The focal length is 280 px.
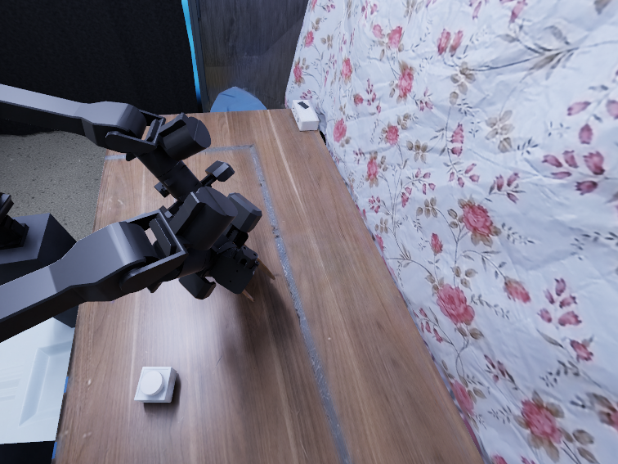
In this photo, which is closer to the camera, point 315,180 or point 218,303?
point 218,303

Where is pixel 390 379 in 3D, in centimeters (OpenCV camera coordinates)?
(16.6, 30.9, 64.6)

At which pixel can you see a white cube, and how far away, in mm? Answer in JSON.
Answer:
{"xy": [165, 371], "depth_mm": 528}

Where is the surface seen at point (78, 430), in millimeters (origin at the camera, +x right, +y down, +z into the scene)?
(-413, 350, 499)

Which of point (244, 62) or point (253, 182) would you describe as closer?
point (253, 182)

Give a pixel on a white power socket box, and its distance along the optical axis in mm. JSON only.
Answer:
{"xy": [301, 109], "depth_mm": 1060}

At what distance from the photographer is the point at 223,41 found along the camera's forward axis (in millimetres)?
1832

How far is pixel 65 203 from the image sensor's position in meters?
1.66

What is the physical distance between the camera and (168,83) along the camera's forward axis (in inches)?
75.40

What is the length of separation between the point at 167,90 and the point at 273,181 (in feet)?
5.49

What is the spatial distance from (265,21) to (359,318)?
2023 mm

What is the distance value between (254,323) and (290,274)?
0.488ft

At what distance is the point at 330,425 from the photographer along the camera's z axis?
0.58 m

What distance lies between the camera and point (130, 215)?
2.437 feet

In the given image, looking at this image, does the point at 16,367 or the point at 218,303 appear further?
the point at 16,367

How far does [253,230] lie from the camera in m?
0.79

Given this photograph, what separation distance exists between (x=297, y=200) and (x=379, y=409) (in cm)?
55.2

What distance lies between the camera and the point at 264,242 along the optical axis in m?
0.77

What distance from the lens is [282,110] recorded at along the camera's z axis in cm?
111.8
